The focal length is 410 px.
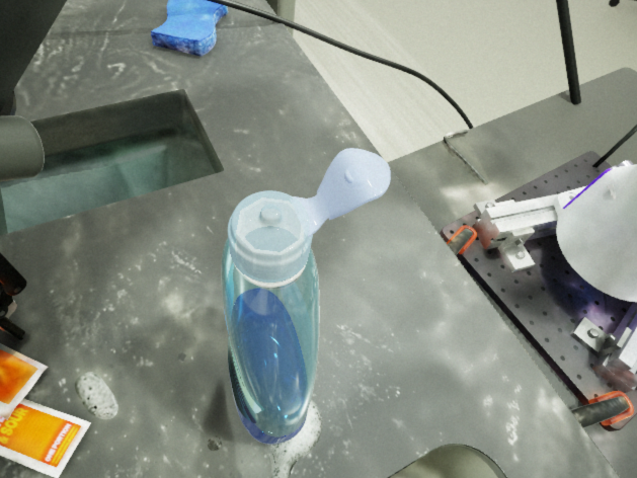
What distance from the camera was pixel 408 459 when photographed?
1.055 ft

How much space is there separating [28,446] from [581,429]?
17.04 inches

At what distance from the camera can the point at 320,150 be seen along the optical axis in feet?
1.598

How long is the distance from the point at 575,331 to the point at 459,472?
0.242m

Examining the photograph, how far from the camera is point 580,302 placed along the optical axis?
1.766ft

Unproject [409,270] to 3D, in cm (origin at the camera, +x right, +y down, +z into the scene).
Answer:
(9.1, 3.2, 41.3)

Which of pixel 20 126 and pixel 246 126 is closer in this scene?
pixel 20 126

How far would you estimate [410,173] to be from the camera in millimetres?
644

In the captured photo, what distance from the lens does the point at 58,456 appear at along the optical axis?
293mm

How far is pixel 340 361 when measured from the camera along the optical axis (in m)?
0.357

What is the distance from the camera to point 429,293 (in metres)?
0.402

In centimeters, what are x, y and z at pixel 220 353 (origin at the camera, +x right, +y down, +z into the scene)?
(-8.3, 9.7, 34.8)

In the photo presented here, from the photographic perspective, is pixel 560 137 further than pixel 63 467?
Yes

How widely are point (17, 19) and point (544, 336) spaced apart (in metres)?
0.574

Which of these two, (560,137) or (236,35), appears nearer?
(236,35)

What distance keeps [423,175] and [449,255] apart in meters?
0.248

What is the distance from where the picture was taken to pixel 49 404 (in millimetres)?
314
